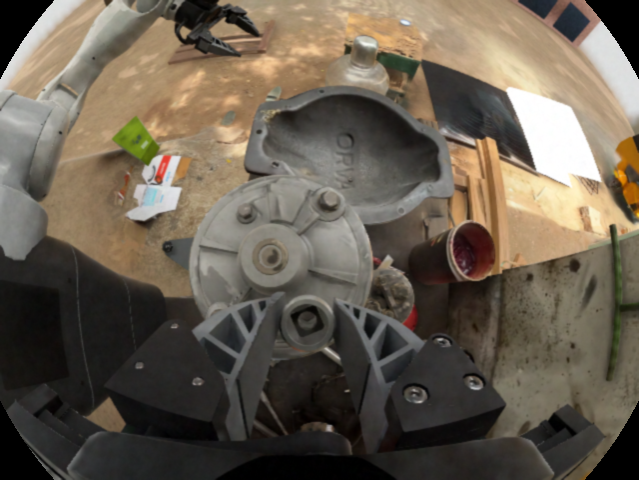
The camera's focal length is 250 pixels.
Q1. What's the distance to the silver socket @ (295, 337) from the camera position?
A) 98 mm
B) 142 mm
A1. A

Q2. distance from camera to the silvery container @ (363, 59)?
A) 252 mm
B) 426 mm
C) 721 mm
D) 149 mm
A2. C

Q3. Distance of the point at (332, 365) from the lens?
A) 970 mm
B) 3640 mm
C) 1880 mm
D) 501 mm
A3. D

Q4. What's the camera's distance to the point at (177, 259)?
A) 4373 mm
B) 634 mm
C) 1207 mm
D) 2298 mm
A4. C

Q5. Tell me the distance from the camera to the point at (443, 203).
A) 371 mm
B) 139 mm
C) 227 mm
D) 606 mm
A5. D

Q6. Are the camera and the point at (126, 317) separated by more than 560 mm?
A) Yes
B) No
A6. B

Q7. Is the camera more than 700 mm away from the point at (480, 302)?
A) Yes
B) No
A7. B

